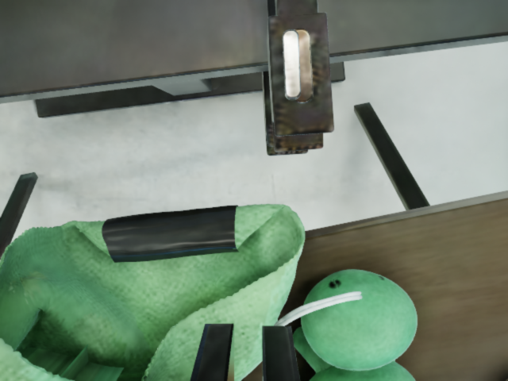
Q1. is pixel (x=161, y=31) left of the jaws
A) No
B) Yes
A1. B

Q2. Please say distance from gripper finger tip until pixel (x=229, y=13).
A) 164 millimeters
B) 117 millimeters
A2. B

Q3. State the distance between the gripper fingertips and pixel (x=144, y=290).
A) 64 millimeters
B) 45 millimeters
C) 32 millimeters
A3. A

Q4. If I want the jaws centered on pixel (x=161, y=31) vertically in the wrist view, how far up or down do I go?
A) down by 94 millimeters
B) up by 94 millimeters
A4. B

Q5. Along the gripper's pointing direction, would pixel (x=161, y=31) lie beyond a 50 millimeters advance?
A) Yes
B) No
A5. A

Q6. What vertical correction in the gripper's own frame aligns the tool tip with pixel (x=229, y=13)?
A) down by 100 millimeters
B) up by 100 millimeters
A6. B

